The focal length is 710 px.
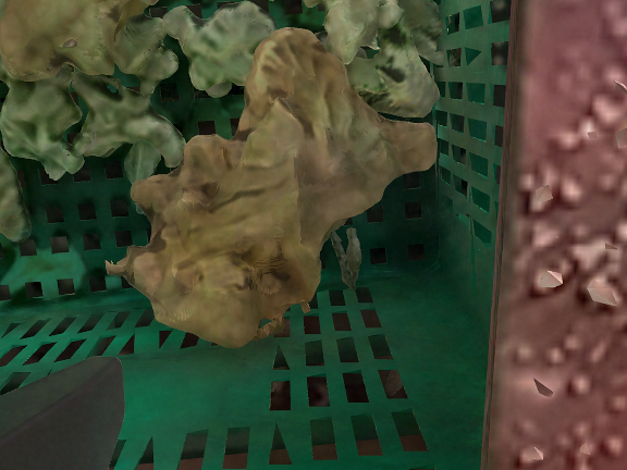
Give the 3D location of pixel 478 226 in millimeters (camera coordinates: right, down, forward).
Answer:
(83, -4, 355)

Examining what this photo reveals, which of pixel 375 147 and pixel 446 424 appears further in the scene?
pixel 375 147

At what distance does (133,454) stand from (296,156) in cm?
15.2

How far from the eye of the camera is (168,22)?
0.40 metres

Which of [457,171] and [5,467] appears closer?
[5,467]

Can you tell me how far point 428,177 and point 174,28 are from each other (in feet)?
0.58

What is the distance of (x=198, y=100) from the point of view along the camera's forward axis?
426 millimetres

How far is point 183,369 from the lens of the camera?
0.34 meters

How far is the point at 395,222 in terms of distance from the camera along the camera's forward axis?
448 millimetres

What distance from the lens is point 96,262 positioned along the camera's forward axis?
44.6 centimetres

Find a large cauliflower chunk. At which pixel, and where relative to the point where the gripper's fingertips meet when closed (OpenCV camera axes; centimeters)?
(306, 150), offset (-1.6, -6.6, 23.9)

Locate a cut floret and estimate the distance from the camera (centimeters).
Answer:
(228,48), 39.1 centimeters

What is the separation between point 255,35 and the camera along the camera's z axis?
39.4cm

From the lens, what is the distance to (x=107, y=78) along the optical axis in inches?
15.87

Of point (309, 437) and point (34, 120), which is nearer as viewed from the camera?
point (309, 437)

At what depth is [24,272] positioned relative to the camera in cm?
44.6

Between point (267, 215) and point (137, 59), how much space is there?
0.397ft

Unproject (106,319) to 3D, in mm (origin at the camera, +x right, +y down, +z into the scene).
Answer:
(-124, 51, 426)

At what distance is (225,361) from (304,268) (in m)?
0.06
